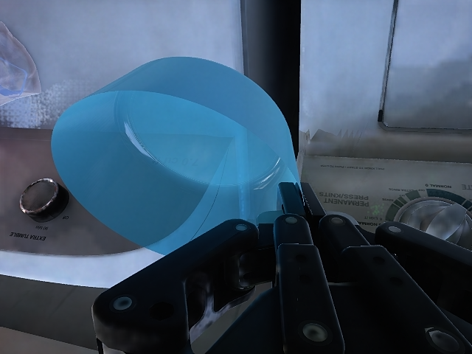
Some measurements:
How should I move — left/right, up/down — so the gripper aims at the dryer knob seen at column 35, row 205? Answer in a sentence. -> That's 25.4 centimetres to the left and 10.3 centimetres down.
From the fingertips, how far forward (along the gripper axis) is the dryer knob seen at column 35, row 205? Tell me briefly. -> 21.1 centimetres in the pointing direction.
